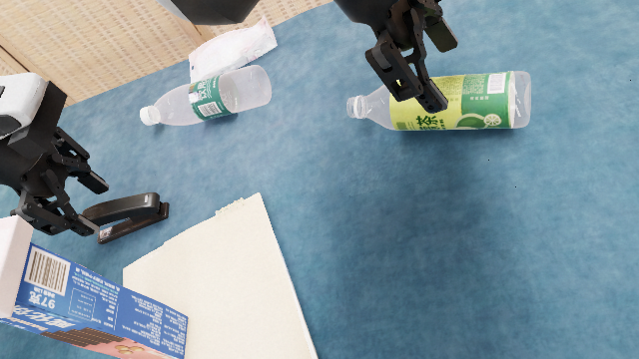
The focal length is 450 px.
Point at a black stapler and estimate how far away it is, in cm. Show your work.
Location: (143, 207)
Opposite edges: (120, 197), (134, 231)
Size in the image = √((134 − 120)² + (231 − 197)²) = 37 px
Physical size ≈ 5.4 cm
Depth = focal length × physical size / size in the image = 450 × 5.4 / 37 = 65.7 cm
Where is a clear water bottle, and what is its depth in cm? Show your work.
Location: (197, 103)
Opposite edges: (149, 116), (269, 81)
Size in the image = √((269 − 149)² + (116 − 81)²) = 125 px
Physical size ≈ 20.9 cm
Depth = focal length × physical size / size in the image = 450 × 20.9 / 125 = 75.2 cm
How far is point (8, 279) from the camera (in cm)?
34.3
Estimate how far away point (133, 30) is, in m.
1.132
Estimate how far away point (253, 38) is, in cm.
77.4
